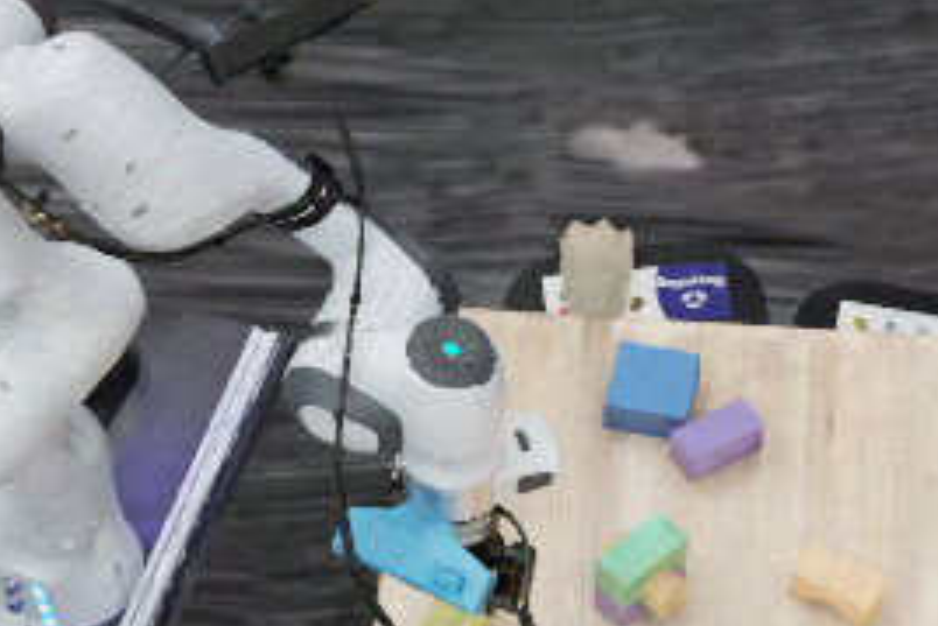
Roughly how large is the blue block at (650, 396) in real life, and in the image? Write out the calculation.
Real size ≈ 8.4 cm
Opposite edges: (643, 432), (660, 346)
Size in pixels = √((660 - 643)² + (432 - 346)²) = 88 px
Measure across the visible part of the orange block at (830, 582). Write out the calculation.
Real size ≈ 8.4 cm
Opposite edges: (795, 565), (881, 608)
Size in pixels = √((881 - 795)² + (608 - 565)²) = 96 px
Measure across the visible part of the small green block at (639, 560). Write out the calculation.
Real size ≈ 8.4 cm
Opposite edges: (602, 590), (678, 530)
Size in pixels = √((678 - 602)² + (590 - 530)²) = 97 px
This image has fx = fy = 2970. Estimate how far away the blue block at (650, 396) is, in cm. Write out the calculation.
Depth = focal length · real size / size in pixels = 2970 · 8.4 / 88 = 283.5 cm
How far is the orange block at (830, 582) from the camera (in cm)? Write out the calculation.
Depth = focal length · real size / size in pixels = 2970 · 8.4 / 96 = 259.9 cm
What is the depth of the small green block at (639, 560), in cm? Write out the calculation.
Depth = focal length · real size / size in pixels = 2970 · 8.4 / 97 = 257.2 cm
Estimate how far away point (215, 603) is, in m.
3.84
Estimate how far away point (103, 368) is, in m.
2.54
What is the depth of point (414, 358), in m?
2.29
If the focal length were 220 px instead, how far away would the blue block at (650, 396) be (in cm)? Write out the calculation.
Depth = focal length · real size / size in pixels = 220 · 8.4 / 88 = 21.0 cm
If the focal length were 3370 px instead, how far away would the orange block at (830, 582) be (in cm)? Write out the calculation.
Depth = focal length · real size / size in pixels = 3370 · 8.4 / 96 = 294.9 cm
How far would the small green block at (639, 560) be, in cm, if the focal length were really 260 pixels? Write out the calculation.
Depth = focal length · real size / size in pixels = 260 · 8.4 / 97 = 22.5 cm
